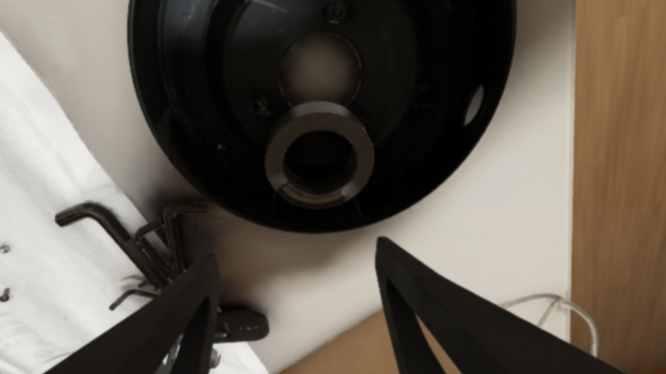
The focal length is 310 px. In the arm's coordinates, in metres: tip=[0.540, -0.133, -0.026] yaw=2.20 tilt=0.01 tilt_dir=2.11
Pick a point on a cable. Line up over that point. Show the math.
Cable: at (582, 313)
Going straight down, the gripper lands at: (293, 187)
Offset right in the picture ≈ 0.236 m
Offset up in the picture ≈ -0.157 m
Picture right, in the arm's axes = (cos(yaw), sin(yaw)) = (cos(2.20), sin(2.20)) = (-0.589, 0.808)
Picture up, in the arm's axes = (-sin(yaw), cos(yaw)) = (-0.808, -0.589)
Move = offset right × picture right + offset up × picture up = 0.236 × (-0.589, 0.808) + (-0.157) × (-0.808, -0.589) = (-0.012, 0.283) m
Goal = tip + move = (0.540, -0.133) + (-0.012, 0.283) = (0.528, 0.150) m
Distance to move = √((-0.012)² + 0.283²) = 0.283 m
Lined up already (within 0.02 m)? 0.283 ≥ 0.02, so no
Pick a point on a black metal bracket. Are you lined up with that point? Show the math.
Black metal bracket: at (242, 322)
Going straight down, the gripper lands at: (293, 187)
Offset right in the picture ≈ -0.046 m
Offset up in the picture ≈ -0.128 m
Picture right, in the arm's axes = (cos(yaw), sin(yaw)) = (cos(2.20), sin(2.20)) = (-0.589, 0.808)
Picture up, in the arm's axes = (-sin(yaw), cos(yaw)) = (-0.808, -0.589)
Move = offset right × picture right + offset up × picture up = -0.046 × (-0.589, 0.808) + (-0.128) × (-0.808, -0.589) = (0.131, 0.038) m
Goal = tip + move = (0.540, -0.133) + (0.131, 0.038) = (0.671, -0.095) m
Distance to move = √(0.131² + 0.038²) = 0.136 m
Lined up (within 0.02 m)? 0.136 ≥ 0.02, so no
